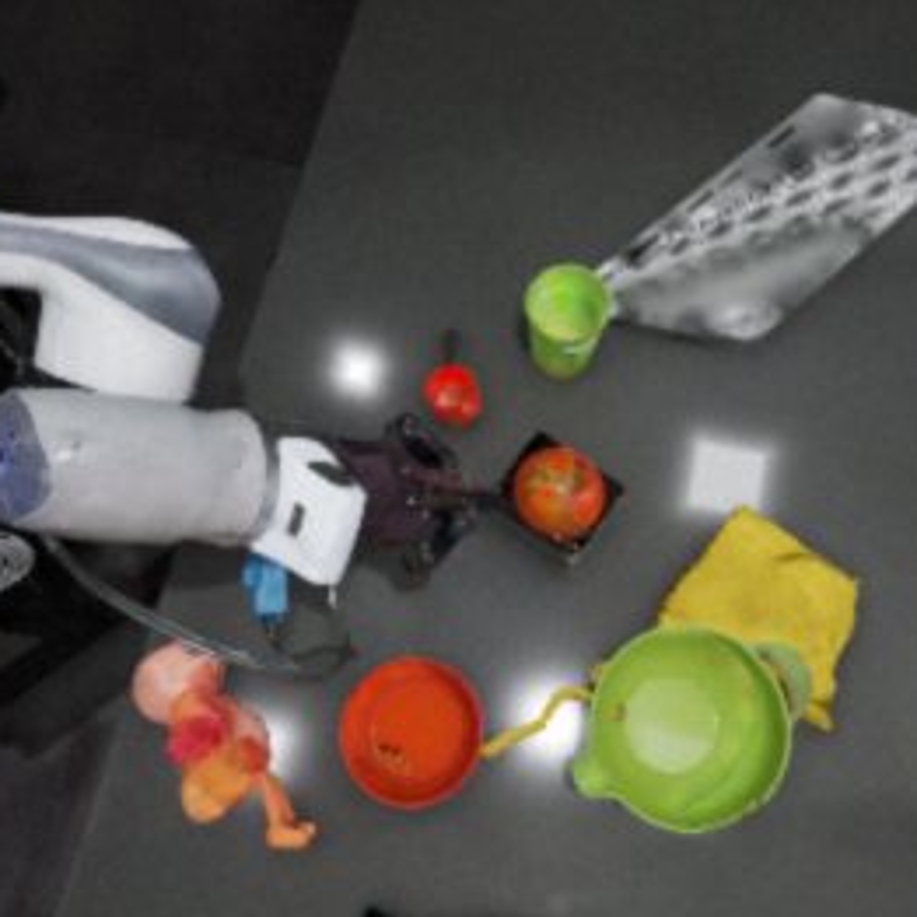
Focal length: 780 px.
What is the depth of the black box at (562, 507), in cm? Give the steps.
Actual size ~ 11.1 cm
Edge pixels: (509, 469), (598, 533)
Size in the image = sqrt((598 - 509)**2 + (533 - 469)**2) = 110 px
Distance = focal length * actual size / size in the image = 780 * 11.1 / 110 = 78.7 cm
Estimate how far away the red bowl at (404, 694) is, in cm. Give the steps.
Actual size ~ 14.3 cm
Edge pixels: (411, 658), (411, 808)
Size in the image = 808 - 658 = 150 px
Distance = focal length * actual size / size in the image = 780 * 14.3 / 150 = 74.4 cm
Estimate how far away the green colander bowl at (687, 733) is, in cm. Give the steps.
Actual size ~ 19.0 cm
Edge pixels: (595, 686), (786, 759)
Size in the image = sqrt((786 - 595)**2 + (759 - 686)**2) = 204 px
Distance = focal length * actual size / size in the image = 780 * 19.0 / 204 = 72.6 cm
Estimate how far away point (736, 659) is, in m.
0.77
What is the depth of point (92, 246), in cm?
44.4
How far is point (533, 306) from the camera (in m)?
0.84
